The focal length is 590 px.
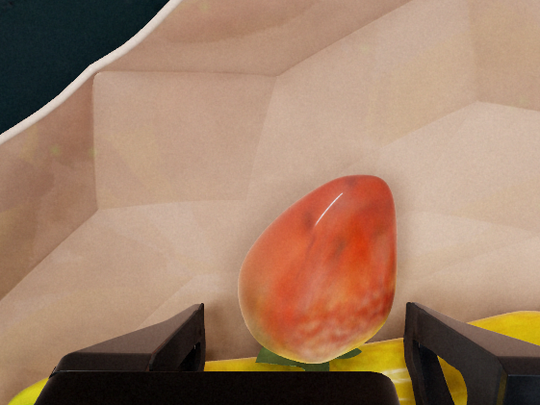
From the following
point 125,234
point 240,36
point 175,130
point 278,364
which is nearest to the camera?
point 240,36

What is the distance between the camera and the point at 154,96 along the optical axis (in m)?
0.15

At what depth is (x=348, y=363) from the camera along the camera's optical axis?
21.8 centimetres

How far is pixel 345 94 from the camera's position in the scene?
17.4cm

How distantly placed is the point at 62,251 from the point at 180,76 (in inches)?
2.51

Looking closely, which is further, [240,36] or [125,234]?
[125,234]

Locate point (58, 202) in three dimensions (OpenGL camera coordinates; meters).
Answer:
(-0.055, 0.000, -0.153)

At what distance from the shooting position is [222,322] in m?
0.22

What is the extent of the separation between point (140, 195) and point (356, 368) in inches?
4.05

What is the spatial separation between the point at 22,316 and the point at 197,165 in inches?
2.60

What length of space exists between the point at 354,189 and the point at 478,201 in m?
0.06

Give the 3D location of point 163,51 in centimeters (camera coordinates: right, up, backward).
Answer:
(-2.4, 3.3, -13.0)

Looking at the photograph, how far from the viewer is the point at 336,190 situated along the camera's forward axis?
0.17 metres

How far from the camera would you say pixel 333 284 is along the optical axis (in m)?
0.18

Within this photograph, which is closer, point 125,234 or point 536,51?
point 536,51

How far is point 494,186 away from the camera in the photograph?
0.20 meters

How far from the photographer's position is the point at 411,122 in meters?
0.19

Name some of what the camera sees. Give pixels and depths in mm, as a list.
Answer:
- small strawberry [315,244]: 173 mm
